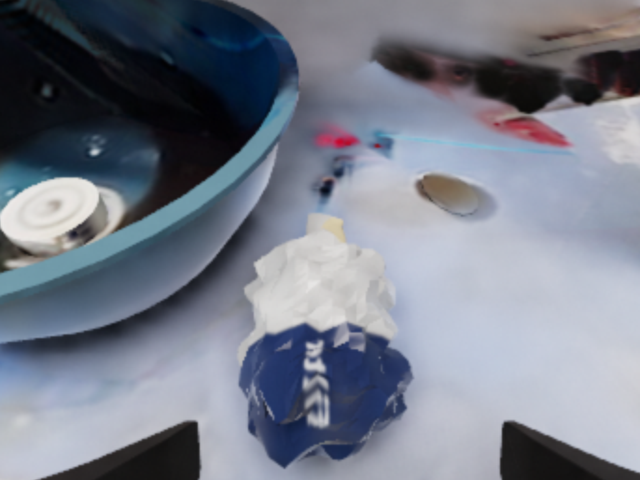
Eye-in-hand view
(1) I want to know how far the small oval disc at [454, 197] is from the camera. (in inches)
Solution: approx. 9.4 in
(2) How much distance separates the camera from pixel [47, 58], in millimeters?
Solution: approx. 271 mm
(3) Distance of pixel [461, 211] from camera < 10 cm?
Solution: no
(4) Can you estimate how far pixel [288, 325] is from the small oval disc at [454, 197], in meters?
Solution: approx. 0.140 m
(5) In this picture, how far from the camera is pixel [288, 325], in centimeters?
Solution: approx. 14.2 cm
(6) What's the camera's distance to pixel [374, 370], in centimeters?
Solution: approx. 13.6 cm
